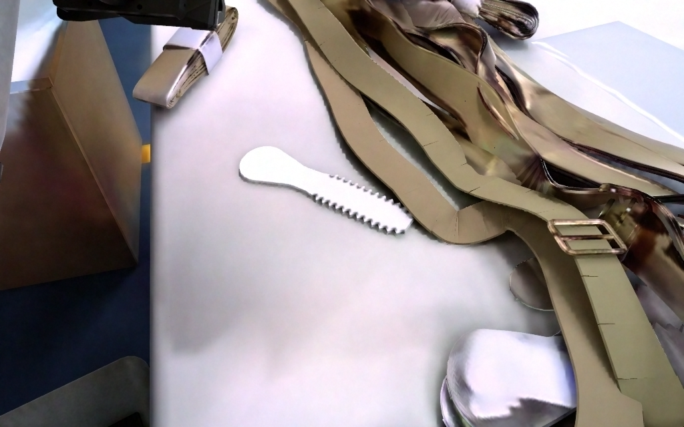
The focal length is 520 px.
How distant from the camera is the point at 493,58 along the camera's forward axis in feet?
1.82

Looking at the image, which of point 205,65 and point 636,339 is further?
point 205,65

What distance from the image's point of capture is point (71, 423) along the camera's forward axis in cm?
92.1

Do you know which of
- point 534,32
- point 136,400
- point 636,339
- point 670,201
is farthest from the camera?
point 136,400

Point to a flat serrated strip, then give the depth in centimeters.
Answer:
(262, 168), 49.7 centimeters

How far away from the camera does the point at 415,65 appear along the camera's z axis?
560mm

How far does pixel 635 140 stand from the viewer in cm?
49.6

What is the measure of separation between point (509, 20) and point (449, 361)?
45.1 cm

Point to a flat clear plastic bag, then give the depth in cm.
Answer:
(593, 53), 63.1 cm

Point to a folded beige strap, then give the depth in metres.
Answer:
[163,81], 0.555 metres

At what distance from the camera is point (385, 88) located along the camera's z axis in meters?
0.56

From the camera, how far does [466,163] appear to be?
0.49m

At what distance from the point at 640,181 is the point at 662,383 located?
172 mm

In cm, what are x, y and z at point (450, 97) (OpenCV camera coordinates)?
(11.0, -11.8, 52.7)

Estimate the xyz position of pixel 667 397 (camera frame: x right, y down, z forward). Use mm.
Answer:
(195, 110, 312)

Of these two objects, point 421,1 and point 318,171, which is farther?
point 421,1

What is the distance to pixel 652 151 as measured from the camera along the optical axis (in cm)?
45.6

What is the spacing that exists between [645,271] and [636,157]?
0.367ft

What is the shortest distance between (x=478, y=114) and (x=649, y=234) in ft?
0.63

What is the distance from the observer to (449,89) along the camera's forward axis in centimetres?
52.8
